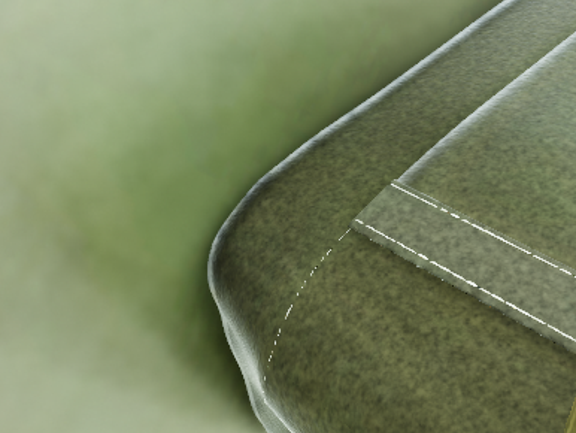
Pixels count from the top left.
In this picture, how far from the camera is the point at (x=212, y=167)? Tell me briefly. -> The depth is 334 mm.
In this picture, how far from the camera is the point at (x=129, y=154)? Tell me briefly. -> The depth is 304 mm.
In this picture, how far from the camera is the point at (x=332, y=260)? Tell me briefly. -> The depth is 313 mm.
